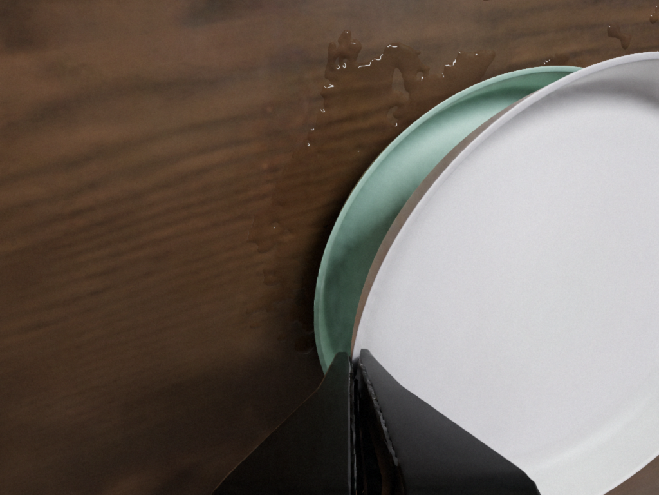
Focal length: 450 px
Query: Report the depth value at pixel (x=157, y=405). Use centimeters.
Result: 20.1 cm.
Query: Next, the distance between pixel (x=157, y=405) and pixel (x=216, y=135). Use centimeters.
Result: 12.2 cm.
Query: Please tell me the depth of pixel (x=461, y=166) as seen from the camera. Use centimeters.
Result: 14.1 cm.
